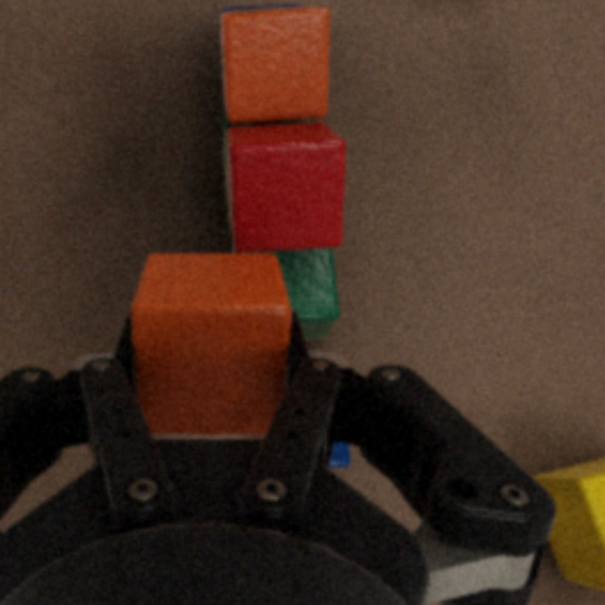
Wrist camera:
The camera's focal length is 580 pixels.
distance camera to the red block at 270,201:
25.1 cm
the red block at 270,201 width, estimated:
4.9 cm
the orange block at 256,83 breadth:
5.0 cm
